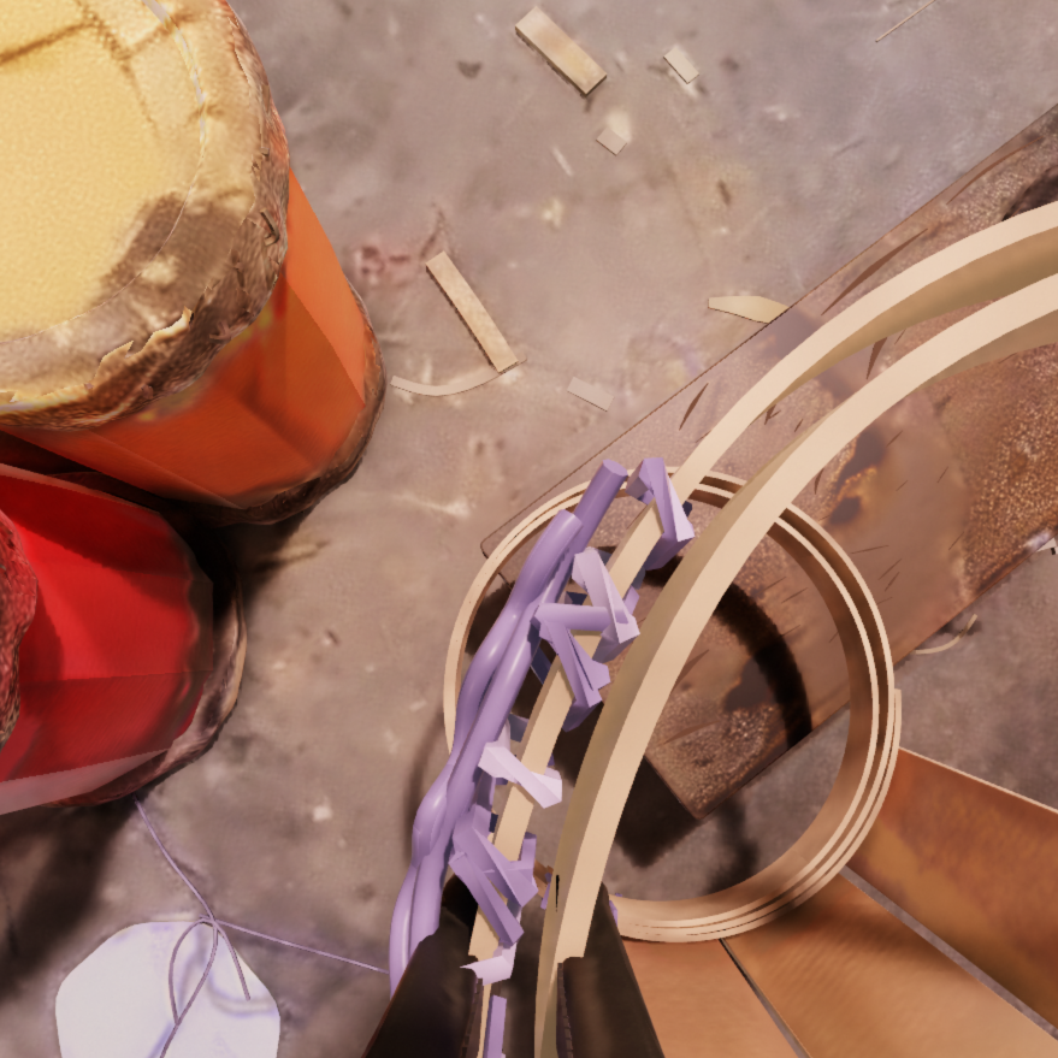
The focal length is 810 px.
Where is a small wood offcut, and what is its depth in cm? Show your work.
Location: (545, 40)
Edges: (524, 16), (596, 86)
Size in the image = sqrt((596 - 524)^2 + (86 - 16)^2) = 100 px
Real size: about 6.5 cm
Distance = focal length * real size / size in the image = 810 * 6.5 / 100 = 52.6 cm
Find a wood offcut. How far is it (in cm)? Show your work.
Location: (464, 299)
Edges: (434, 256), (509, 367)
Size in the image = sqrt((509 - 434)^2 + (367 - 256)^2) = 134 px
Real size: about 8.4 cm
Distance = focal length * real size / size in the image = 810 * 8.4 / 134 = 50.8 cm
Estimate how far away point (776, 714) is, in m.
0.389
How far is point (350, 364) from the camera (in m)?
0.429
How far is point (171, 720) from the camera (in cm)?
43.5
